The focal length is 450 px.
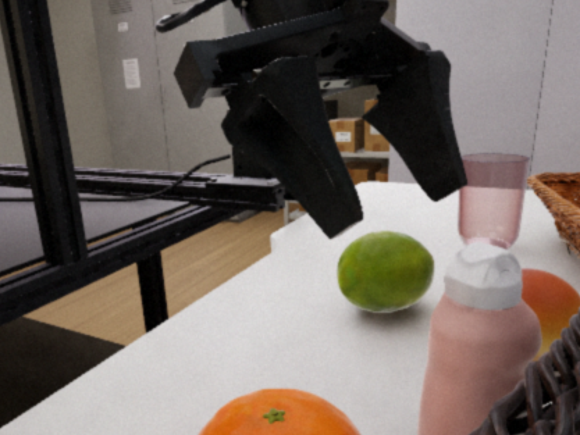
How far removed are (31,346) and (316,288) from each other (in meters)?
0.59

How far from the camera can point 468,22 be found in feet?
4.19

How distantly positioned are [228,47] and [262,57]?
0.062ft

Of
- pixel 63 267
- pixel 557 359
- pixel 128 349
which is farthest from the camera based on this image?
pixel 63 267

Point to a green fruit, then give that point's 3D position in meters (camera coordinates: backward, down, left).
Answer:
(377, 261), at (-0.337, 0.033, -0.066)

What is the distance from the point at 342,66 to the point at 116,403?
240mm

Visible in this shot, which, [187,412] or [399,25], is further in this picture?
[399,25]

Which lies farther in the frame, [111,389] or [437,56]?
[111,389]

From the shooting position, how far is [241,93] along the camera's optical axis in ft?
0.62

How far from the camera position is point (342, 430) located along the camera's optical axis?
0.16 metres

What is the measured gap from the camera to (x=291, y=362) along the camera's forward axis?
1.010ft

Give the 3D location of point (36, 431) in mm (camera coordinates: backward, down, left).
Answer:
(-249, 121, 143)

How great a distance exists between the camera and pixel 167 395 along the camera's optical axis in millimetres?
277

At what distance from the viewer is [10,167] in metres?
0.97

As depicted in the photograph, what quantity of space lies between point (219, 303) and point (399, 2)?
49.86 inches

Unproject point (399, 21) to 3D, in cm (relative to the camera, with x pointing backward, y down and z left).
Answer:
(-137.0, -59.7, -33.4)

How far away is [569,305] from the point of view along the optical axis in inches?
11.17

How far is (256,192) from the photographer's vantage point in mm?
626
